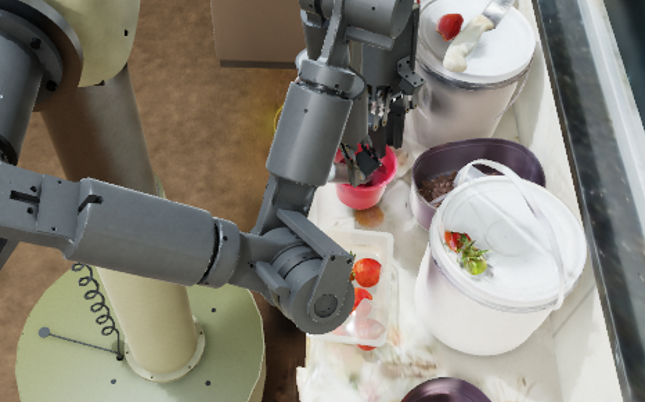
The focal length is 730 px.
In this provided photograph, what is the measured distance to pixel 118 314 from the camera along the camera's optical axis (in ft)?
4.820

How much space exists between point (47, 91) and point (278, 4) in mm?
1847

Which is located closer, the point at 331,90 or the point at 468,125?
the point at 331,90

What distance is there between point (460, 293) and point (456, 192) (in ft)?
0.429

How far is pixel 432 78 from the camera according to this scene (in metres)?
1.102

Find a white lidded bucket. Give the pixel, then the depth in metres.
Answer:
[444, 296], 0.924 metres

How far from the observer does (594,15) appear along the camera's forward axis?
1101 millimetres

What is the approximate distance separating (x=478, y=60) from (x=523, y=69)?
70 mm

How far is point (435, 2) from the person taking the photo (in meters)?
1.154

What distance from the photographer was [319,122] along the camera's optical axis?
2.358 ft

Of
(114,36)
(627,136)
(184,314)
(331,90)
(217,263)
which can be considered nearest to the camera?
(217,263)

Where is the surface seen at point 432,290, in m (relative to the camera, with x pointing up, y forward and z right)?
(-0.116, 0.952, 0.140)

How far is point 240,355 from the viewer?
1721 mm

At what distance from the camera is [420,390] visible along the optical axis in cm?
96.0

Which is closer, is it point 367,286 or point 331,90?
point 331,90

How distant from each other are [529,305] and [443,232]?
13.0 cm

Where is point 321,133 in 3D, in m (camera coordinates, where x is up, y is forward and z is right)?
(0.067, 0.722, -0.001)

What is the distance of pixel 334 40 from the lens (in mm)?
711
